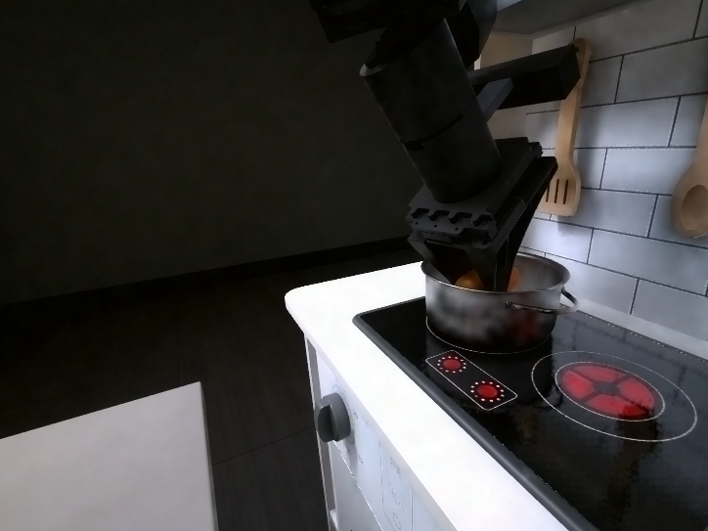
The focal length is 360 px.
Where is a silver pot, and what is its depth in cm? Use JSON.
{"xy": [465, 306], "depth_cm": 27.5}
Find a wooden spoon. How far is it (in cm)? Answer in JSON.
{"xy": [700, 202], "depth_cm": 26.2}
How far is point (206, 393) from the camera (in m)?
1.15
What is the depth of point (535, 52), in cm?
37.6
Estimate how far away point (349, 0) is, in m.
0.18
